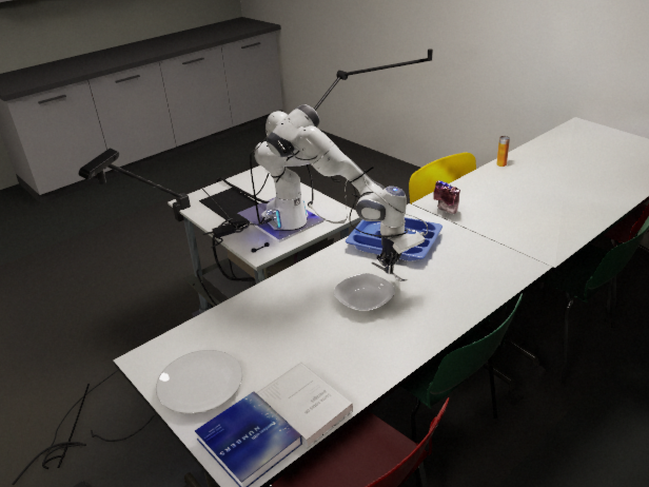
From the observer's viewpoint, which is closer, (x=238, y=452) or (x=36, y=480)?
(x=238, y=452)

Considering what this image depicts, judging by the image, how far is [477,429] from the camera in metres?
2.601

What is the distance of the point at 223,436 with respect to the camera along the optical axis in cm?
168.0

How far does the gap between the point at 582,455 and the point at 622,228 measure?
1.234 meters

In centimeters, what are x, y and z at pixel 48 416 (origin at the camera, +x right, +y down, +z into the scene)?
(-130.1, 81.8, 279.7)

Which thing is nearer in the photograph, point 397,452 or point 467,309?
point 397,452

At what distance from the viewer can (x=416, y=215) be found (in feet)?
8.955

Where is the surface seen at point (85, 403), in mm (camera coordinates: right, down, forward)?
(-1151, 770, 2857)

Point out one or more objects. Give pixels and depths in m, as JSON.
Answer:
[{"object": "green chair", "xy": [449, 376], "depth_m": 2.044}, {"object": "white book", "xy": [314, 417], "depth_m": 1.720}, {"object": "white flat plate", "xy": [210, 388], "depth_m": 1.885}, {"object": "white deep plate", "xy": [360, 292], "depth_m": 2.261}, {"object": "blue book", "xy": [263, 435], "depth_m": 1.676}]

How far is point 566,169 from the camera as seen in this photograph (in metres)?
3.039

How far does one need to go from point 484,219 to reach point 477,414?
2.875 feet

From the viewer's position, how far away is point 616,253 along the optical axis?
241.9cm

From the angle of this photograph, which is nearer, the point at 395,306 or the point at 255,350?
the point at 255,350

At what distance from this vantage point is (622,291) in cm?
333.9

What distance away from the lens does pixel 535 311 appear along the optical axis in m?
3.237

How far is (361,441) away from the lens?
2044 millimetres

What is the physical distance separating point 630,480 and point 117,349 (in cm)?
248.5

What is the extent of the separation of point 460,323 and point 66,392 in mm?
1992
